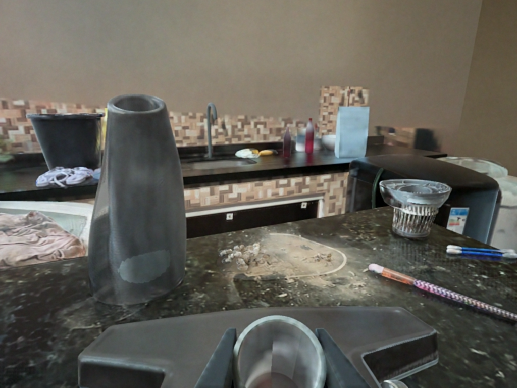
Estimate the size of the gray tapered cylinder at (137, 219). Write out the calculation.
Real span ~ 18.8 cm
Endpoints: (137, 93), (137, 303)
Span in pixels = 303 - 93 = 210 px
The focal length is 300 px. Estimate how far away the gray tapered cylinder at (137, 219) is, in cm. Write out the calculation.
Distance = focal length * real span / span in pixels = 300 * 18.8 / 210 = 26.9 cm
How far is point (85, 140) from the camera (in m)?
1.277
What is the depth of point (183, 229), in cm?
30.9
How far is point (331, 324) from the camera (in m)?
0.206
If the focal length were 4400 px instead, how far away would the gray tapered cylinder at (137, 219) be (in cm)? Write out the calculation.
Distance = focal length * real span / span in pixels = 4400 * 18.8 / 210 = 393.9 cm
